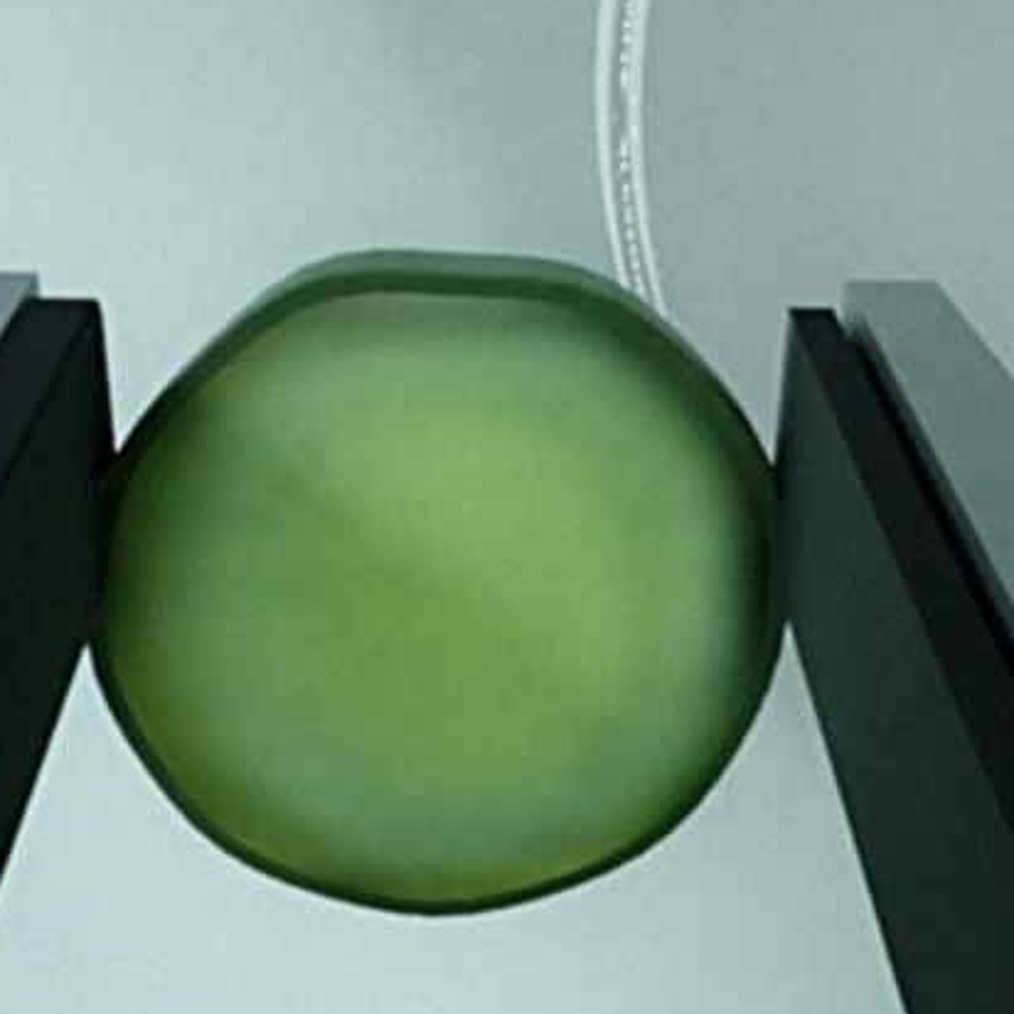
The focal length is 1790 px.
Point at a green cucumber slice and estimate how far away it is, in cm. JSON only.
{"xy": [518, 695], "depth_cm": 8.2}
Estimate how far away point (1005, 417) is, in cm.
6.7
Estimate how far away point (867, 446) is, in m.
0.066
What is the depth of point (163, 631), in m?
0.080
